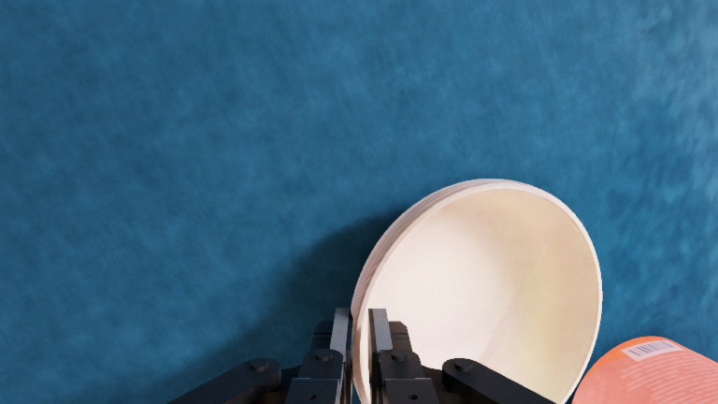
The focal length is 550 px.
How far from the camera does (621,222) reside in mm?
291

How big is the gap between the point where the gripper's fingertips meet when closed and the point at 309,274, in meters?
0.057

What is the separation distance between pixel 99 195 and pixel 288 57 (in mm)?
95

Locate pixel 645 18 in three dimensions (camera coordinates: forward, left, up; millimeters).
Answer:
(269, -140, 90)

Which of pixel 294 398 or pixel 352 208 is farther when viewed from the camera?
pixel 352 208

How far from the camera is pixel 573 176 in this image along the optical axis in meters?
0.277

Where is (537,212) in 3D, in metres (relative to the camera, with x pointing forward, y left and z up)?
(0.240, -0.078, -0.005)

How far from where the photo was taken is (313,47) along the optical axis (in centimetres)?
23.1

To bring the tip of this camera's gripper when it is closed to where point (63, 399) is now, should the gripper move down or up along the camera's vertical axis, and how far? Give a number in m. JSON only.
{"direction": "down", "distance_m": 0.033}

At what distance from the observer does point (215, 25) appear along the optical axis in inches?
8.62

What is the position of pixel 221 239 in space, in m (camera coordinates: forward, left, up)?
(0.238, 0.059, -0.016)

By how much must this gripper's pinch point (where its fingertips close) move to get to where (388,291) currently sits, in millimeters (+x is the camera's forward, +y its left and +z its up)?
(45, -13, 11)

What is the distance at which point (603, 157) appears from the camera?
28.0cm

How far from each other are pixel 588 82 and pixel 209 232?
0.630 feet

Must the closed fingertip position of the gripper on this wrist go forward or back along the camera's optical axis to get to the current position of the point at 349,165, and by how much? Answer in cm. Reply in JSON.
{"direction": "forward", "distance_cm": 4.3}

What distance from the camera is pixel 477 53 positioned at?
0.821 feet

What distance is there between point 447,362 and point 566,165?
0.152 metres

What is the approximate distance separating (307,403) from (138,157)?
13.5 cm

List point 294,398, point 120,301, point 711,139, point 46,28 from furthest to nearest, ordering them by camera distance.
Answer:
point 711,139
point 120,301
point 46,28
point 294,398

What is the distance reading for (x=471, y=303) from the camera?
0.879 feet

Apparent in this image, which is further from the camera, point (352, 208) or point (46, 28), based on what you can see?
point (352, 208)

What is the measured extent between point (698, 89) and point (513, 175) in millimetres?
112

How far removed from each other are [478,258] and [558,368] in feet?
0.198

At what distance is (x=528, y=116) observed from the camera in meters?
0.264

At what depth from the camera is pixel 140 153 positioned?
0.727 feet

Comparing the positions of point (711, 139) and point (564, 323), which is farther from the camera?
point (711, 139)

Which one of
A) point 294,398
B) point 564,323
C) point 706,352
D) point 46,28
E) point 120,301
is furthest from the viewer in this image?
point 706,352
